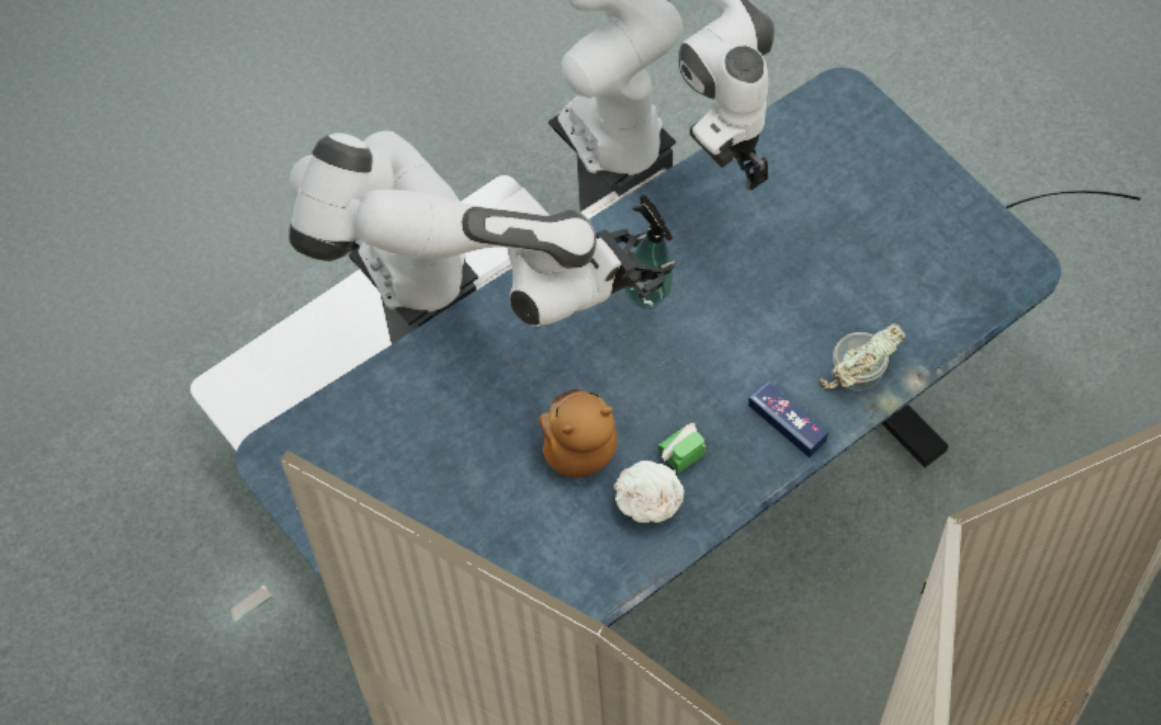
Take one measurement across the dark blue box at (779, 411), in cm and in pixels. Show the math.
Physical span ≈ 16.1 cm
Endpoints: (756, 391), (820, 446)
Span in the image = sqrt((820 - 756)^2 + (446 - 391)^2) = 84 px
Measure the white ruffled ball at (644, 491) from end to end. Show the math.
Physical span ≈ 12.1 cm
Endpoints: (616, 491), (682, 491)
Span in the image = 682 - 616 = 66 px
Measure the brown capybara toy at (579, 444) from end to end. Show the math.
Physical span ≈ 16.5 cm
Endpoints: (571, 389), (584, 476)
Span in the image = sqrt((584 - 571)^2 + (476 - 389)^2) = 88 px
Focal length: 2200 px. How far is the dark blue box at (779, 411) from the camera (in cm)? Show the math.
Depth = focal length * physical span / span in the image = 2200 * 16.1 / 84 = 421.7 cm
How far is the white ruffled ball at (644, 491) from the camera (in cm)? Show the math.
Depth = focal length * physical span / span in the image = 2200 * 12.1 / 66 = 403.3 cm
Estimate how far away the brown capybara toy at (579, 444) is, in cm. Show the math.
Depth = focal length * physical span / span in the image = 2200 * 16.5 / 88 = 412.5 cm
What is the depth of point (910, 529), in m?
4.847
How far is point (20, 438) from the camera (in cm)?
502.1
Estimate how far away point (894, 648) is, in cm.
471.5
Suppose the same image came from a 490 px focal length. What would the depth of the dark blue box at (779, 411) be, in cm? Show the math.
Depth = focal length * physical span / span in the image = 490 * 16.1 / 84 = 93.9 cm
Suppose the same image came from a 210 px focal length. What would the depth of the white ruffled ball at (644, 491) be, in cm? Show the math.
Depth = focal length * physical span / span in the image = 210 * 12.1 / 66 = 38.5 cm
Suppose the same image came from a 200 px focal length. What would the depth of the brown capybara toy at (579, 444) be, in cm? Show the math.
Depth = focal length * physical span / span in the image = 200 * 16.5 / 88 = 37.5 cm
